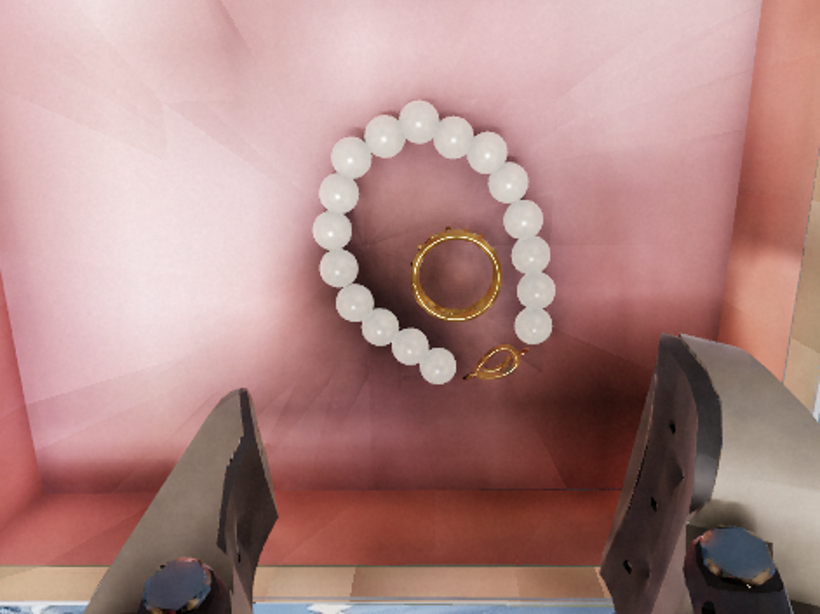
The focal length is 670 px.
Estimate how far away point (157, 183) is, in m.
0.175
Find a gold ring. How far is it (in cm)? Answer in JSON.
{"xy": [443, 313], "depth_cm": 17.3}
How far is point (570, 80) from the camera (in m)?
0.166
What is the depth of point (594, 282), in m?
0.182
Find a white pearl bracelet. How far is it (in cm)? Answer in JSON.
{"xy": [343, 270], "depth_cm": 17.1}
